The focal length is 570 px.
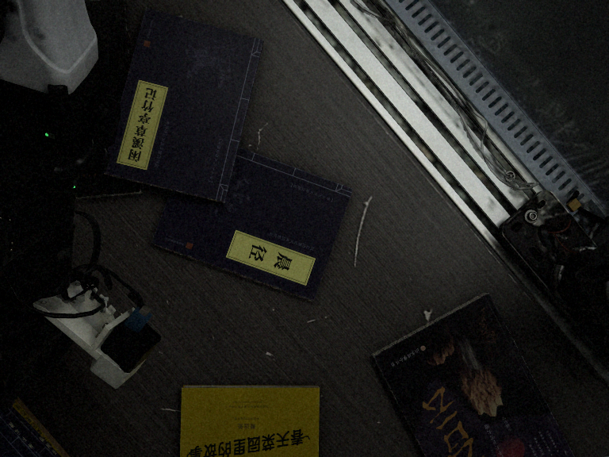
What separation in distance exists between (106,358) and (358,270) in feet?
0.944

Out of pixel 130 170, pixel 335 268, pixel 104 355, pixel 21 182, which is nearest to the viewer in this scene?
pixel 21 182

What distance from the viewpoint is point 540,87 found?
0.649 m

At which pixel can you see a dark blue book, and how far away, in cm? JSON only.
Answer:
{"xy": [178, 148], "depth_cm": 59.8}

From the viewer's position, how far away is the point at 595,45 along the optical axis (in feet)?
2.153

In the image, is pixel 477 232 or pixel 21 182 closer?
pixel 21 182

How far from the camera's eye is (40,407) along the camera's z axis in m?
0.598

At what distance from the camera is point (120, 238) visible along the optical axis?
2.008 ft

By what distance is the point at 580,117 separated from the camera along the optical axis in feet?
2.135

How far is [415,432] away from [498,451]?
0.094 meters

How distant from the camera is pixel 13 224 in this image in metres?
0.361

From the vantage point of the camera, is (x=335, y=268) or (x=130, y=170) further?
(x=335, y=268)

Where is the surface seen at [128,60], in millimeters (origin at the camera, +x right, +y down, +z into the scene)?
(-187, -178, 609)

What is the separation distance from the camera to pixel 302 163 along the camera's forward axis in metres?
0.629

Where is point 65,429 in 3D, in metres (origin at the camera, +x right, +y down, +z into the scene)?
(-0.250, 0.210, 0.599)

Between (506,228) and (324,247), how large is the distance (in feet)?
0.643

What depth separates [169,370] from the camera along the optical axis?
60.9cm

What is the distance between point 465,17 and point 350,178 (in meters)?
0.227
